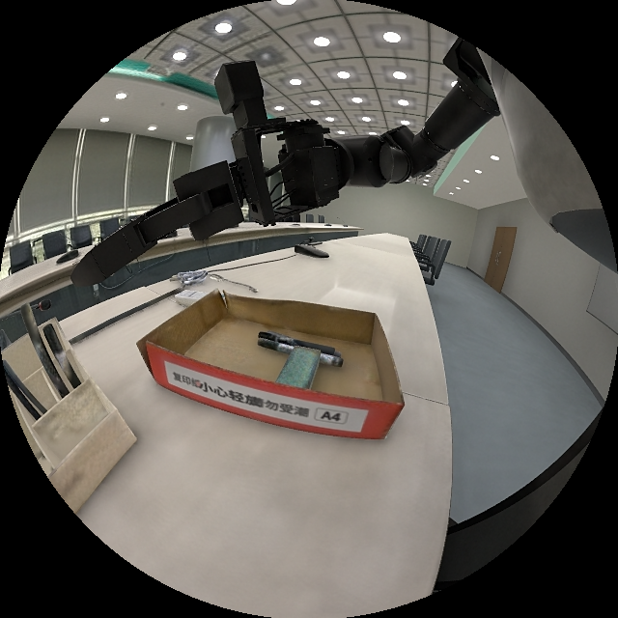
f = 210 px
Determine the distance from the cardboard tray at (226, 349) to point (395, 160).
~43.4 centimetres
What's the extra depth of the thick dark cable at (91, 330) beyond the dark marker at (76, 380)?
~16.1 centimetres
From where this photo was taken, how far away is point (292, 126)?
~15.0 centimetres
Tell me the distance from the camera to the cardboard tray at (226, 349).
~35.3 centimetres
What's the depth of point (395, 160) in this frame?
~27.5 centimetres
Of point (194, 387) and point (254, 157), which sits deeper in the scene?
point (194, 387)
